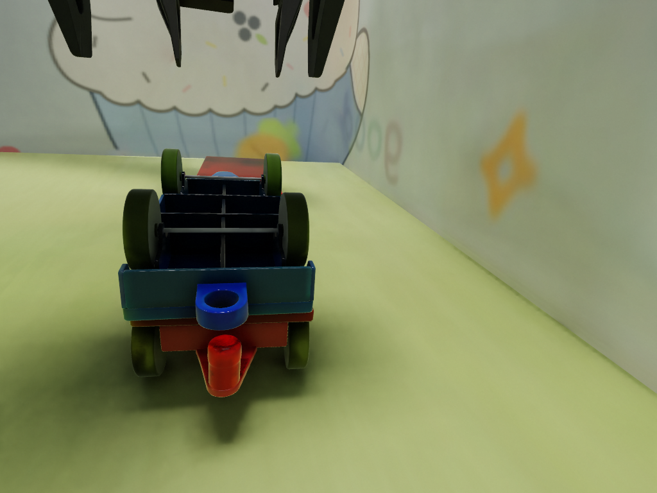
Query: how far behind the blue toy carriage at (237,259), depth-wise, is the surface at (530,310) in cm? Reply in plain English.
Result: Depth-wise, the surface at (530,310) exceeds the blue toy carriage at (237,259) by 8.1cm.
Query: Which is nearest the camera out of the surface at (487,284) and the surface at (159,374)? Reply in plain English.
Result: In the comparison between the surface at (487,284) and the surface at (159,374), the closer to the camera is the surface at (159,374).
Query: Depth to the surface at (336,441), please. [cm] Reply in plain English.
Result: Seen from the camera, the surface at (336,441) lies at a depth of 16.5cm.
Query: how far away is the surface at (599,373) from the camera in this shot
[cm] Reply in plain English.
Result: The depth of the surface at (599,373) is 22.1cm.
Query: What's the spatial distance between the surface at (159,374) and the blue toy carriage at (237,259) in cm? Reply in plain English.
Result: The straight-line distance between the surface at (159,374) and the blue toy carriage at (237,259) is 6.3cm.
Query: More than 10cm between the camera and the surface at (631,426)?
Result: yep
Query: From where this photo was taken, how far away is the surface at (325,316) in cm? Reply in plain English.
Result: From the viewpoint of this photo, the surface at (325,316) is 25.2cm away.
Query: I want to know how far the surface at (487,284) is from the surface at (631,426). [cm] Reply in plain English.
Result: A string stretched from the surface at (487,284) to the surface at (631,426) would measure 13.8cm.
